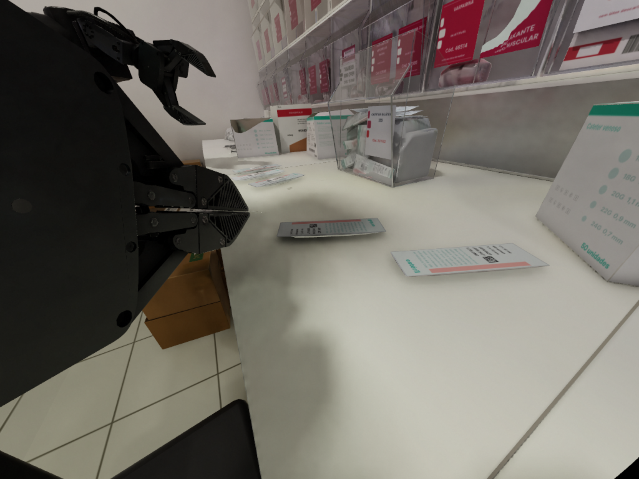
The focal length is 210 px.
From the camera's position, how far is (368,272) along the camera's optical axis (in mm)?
192

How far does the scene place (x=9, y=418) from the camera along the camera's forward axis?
1.029 m

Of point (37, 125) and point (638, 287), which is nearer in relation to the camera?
point (37, 125)

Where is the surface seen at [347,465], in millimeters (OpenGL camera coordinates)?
(11, -93, -87)

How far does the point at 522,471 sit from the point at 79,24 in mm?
845

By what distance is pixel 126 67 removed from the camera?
519 mm

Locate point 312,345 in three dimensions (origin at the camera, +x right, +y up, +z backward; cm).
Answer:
(-0.4, -6.6, -13.3)

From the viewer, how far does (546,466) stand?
0.085 meters

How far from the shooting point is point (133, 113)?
8.7 centimetres

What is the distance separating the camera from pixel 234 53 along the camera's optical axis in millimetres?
1378

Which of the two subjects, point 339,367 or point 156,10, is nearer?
point 339,367

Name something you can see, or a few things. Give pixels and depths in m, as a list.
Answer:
- flat rectangular medical packet [501, 261]: 0.185 m
- open white box [254, 134]: 0.738 m
- carton [199, 325]: 1.329 m
- clear plastic bin [402, 128]: 0.354 m
- tilting wall bin [321, 91]: 0.816 m

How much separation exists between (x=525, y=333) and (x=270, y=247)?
215 mm

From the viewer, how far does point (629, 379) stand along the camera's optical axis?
4.34 inches

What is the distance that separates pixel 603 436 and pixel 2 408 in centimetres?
211.6

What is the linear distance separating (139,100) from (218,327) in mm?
1477

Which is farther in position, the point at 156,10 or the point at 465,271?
the point at 156,10

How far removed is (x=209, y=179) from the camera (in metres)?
0.131
